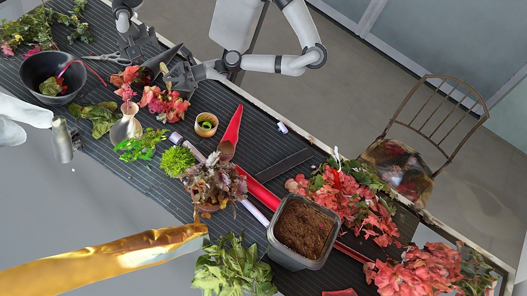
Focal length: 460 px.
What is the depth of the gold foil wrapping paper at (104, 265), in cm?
132.7
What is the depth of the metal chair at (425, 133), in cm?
231.2
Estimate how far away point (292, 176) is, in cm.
178.1
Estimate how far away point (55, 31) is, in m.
1.85
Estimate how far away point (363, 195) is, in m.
1.81
